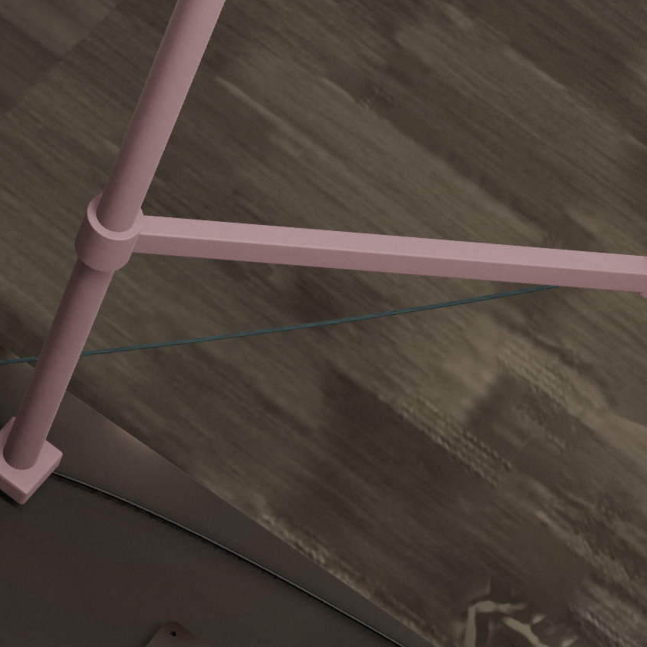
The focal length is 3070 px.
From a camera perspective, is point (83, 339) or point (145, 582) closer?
point (83, 339)

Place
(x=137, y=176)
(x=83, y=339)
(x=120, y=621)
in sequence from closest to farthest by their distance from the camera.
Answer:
1. (x=137, y=176)
2. (x=83, y=339)
3. (x=120, y=621)

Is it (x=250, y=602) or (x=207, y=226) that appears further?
(x=250, y=602)

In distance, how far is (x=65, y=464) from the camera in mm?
2899

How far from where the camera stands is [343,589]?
2.91 meters

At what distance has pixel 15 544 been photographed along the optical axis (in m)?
2.84

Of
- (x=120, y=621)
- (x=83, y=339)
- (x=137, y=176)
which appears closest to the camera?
(x=137, y=176)

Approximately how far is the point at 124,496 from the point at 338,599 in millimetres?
225

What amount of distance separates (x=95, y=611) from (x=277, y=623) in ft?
0.57

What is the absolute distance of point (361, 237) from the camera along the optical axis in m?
2.58

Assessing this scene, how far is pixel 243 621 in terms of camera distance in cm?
285.9

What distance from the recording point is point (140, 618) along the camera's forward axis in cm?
283.2

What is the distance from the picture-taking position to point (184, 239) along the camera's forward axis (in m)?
2.54

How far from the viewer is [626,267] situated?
2645mm

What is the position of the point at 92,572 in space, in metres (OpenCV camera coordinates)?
(-0.214, 0.231, 2.844)

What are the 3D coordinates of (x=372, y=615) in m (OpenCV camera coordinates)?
(0.046, 0.276, 2.900)

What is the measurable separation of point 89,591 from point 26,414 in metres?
0.19

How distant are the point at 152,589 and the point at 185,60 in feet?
2.31

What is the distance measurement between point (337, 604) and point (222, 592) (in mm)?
112

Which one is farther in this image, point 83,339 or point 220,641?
point 220,641

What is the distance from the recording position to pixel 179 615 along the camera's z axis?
2.84 meters

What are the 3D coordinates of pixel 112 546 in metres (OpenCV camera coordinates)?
(-0.198, 0.208, 2.864)

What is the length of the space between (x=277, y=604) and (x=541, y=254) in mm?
469
